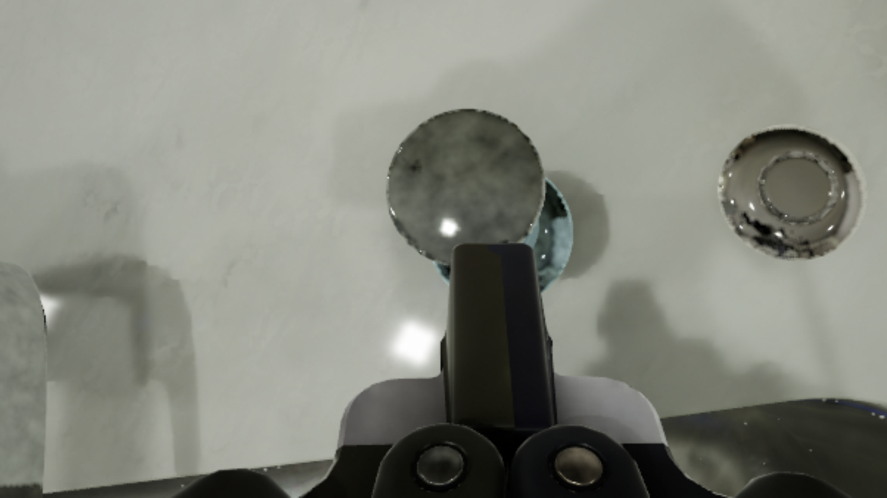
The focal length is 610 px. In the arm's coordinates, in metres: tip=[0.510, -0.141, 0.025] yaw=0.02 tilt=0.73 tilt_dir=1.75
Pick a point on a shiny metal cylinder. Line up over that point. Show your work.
Shiny metal cylinder: at (466, 164)
Spot straight below the gripper: (527, 310)
Offset right in the picture ≈ -0.010 m
Offset up in the picture ≈ 0.031 m
Picture right, in the arm's axes = (cos(yaw), sin(yaw)) = (cos(0.02), sin(0.02)) = (1.000, 0.020)
Picture up, in the arm's axes = (-sin(yaw), cos(yaw)) = (-0.020, 1.000)
Move = offset right × picture right + offset up × picture up = -0.010 × (1.000, 0.020) + 0.031 × (-0.020, 1.000) = (-0.011, 0.031) m
Goal = tip + move = (0.510, -0.141) + (-0.011, 0.031) = (0.499, -0.110) m
Length of the move = √((-0.011)² + 0.031²) = 0.033 m
Lined up to begin with (within 0.02 m)? 0.033 ≥ 0.02, so no
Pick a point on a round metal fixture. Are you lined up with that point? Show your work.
Round metal fixture: at (784, 181)
Spot straight below the gripper: (527, 310)
Offset right in the picture ≈ 0.086 m
Offset up in the picture ≈ 0.042 m
Picture right, in the arm's axes = (cos(yaw), sin(yaw)) = (cos(0.02), sin(0.02)) = (1.000, 0.020)
Picture up, in the arm's axes = (-sin(yaw), cos(yaw)) = (-0.020, 1.000)
Move = offset right × picture right + offset up × picture up = 0.086 × (1.000, 0.020) + 0.042 × (-0.020, 1.000) = (0.085, 0.044) m
Goal = tip + move = (0.510, -0.141) + (0.085, 0.044) = (0.595, -0.097) m
Length of the move = √(0.085² + 0.044²) = 0.096 m
Lined up (within 0.02 m)? 0.096 ≥ 0.02, so no
